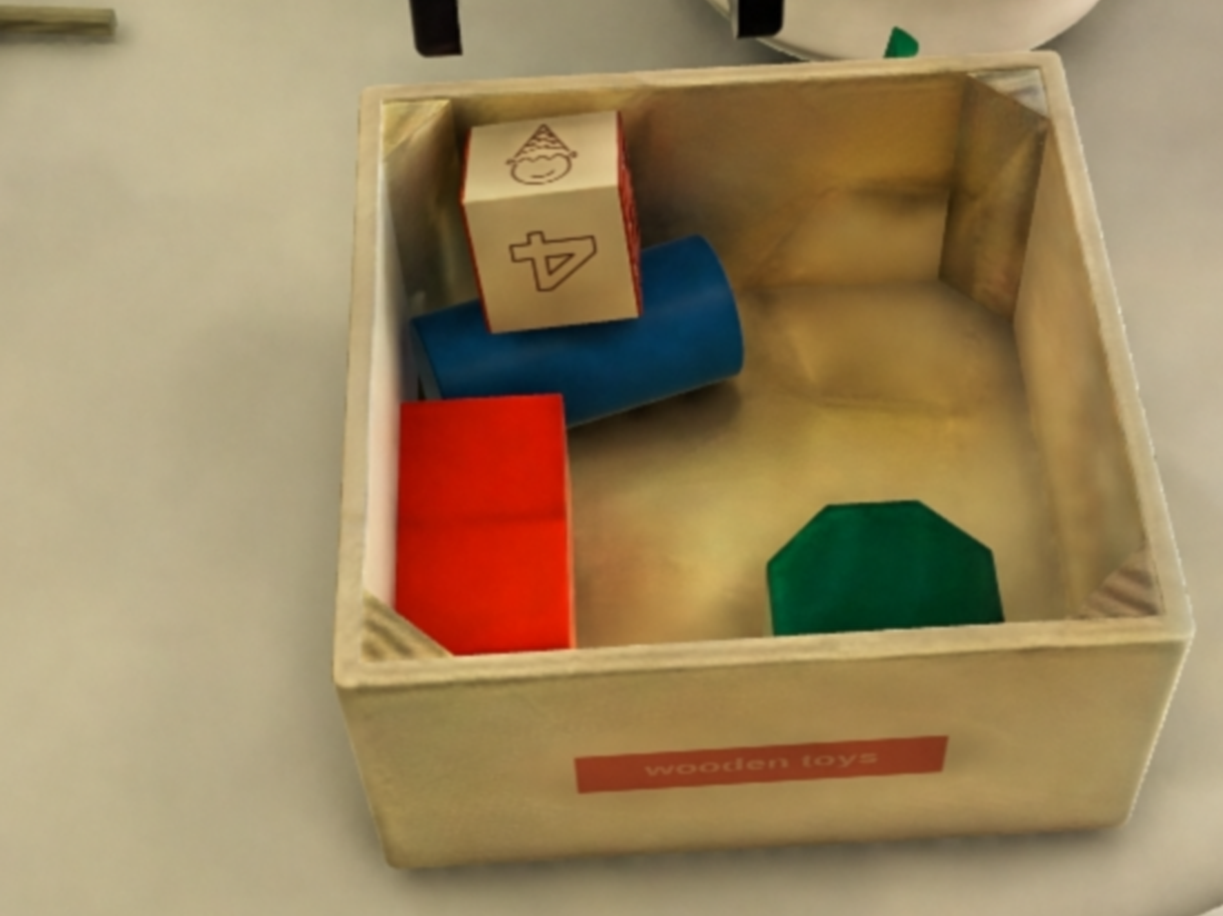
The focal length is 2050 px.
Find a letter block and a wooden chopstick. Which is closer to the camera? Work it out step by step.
Letter block: at (563, 223), depth ≈ 37.1 cm
Wooden chopstick: at (14, 14), depth ≈ 48.4 cm
Comparison: 37.1 < 48.4
Closer to the camera: letter block
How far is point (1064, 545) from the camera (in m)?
0.384
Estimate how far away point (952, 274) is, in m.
0.427
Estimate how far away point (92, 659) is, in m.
0.387
